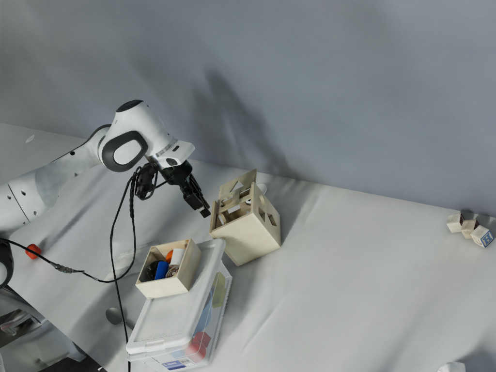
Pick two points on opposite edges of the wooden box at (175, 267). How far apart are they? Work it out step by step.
Real size ≈ 15.8 cm
Opposite edges: (139, 275), (198, 263)
Size in the image = √((198 − 139)² + (275 − 263)²) = 60 px
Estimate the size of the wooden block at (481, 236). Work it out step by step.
Real size ≈ 4.3 cm
Opposite edges: (475, 243), (489, 229)
Size in the image = √((489 − 475)² + (243 − 229)²) = 20 px
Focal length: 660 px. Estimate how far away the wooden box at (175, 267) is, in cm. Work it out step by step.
Depth = focal length × real size / size in the image = 660 × 15.8 / 60 = 173.8 cm
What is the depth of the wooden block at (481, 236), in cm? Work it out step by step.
Depth = focal length × real size / size in the image = 660 × 4.3 / 20 = 141.9 cm
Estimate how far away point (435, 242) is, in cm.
148.1
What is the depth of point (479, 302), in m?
1.303
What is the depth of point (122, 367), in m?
1.794
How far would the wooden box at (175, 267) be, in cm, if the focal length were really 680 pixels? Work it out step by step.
Depth = focal length × real size / size in the image = 680 × 15.8 / 60 = 179.1 cm
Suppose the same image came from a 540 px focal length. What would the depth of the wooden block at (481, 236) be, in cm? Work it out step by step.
Depth = focal length × real size / size in the image = 540 × 4.3 / 20 = 116.1 cm
